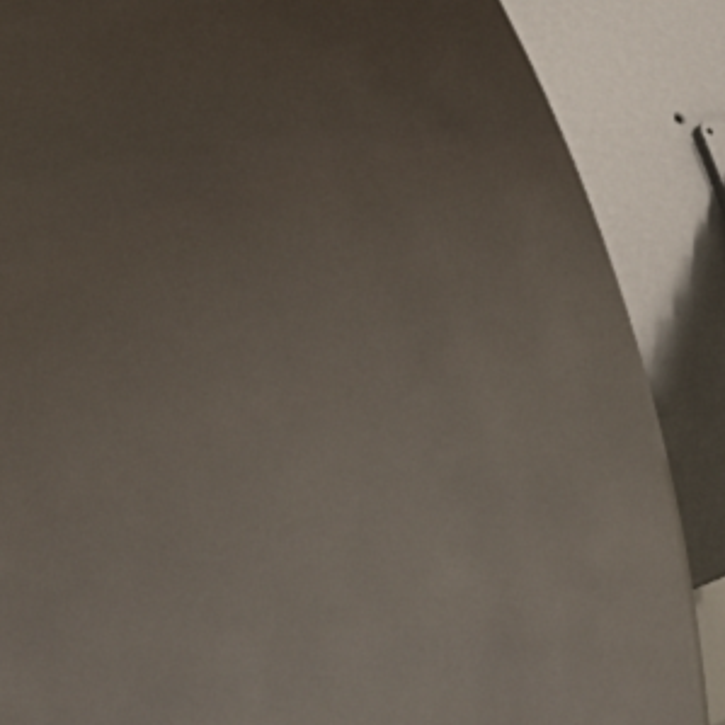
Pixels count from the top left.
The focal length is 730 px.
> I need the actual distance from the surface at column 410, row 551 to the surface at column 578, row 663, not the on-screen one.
0.042m.
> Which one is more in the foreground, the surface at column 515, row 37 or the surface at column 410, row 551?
The surface at column 410, row 551.
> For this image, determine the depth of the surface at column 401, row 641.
0.124m.
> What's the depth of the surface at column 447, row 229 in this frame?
0.139m.
